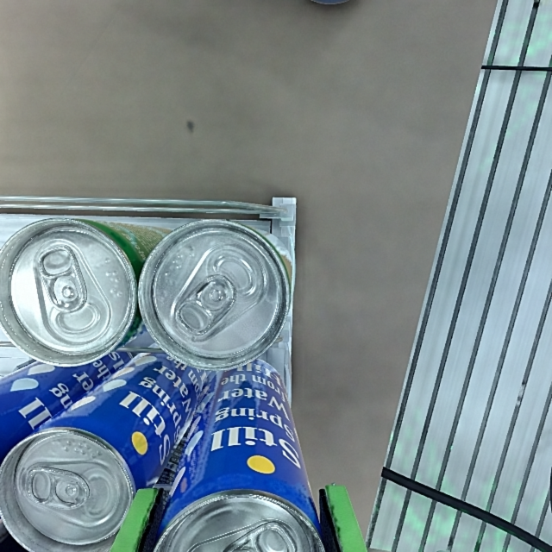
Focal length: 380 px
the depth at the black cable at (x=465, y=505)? About 0.374 m
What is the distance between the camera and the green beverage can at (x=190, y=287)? About 0.134 m
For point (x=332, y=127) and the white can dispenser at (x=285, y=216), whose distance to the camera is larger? Point (x=332, y=127)
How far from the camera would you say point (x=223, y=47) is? About 0.261 m
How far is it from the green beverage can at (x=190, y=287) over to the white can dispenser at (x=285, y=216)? About 0.106 m
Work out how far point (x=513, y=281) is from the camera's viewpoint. About 0.401 m
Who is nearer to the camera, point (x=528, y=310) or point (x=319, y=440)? Point (x=319, y=440)
